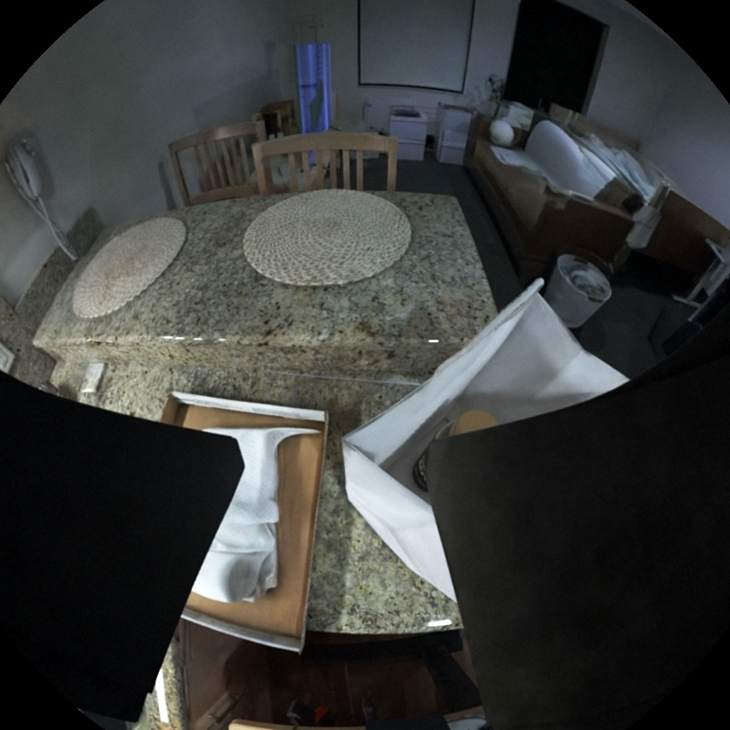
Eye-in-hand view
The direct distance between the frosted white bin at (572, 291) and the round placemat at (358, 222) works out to 149.7 centimeters.
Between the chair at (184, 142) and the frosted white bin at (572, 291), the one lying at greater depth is the frosted white bin.
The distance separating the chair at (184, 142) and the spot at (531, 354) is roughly 152.1 centimeters.
